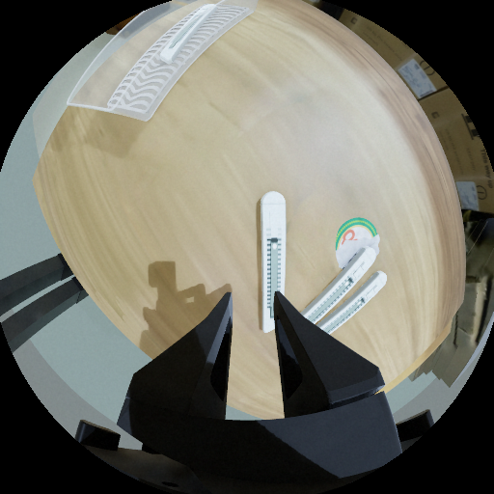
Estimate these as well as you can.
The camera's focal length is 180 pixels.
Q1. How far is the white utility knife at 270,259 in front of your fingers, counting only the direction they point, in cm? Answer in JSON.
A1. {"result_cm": 6.3}

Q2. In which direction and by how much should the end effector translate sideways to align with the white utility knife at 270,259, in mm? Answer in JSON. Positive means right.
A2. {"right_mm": 18}

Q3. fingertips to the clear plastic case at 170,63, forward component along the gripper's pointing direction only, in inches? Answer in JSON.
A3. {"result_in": 3.6}

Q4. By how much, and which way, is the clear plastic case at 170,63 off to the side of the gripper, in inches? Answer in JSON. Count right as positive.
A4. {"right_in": -3.1}

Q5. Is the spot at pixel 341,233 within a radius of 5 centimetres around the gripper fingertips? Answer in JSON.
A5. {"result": false}

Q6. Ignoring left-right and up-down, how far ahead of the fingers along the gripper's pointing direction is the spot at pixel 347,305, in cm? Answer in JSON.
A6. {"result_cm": 4.8}

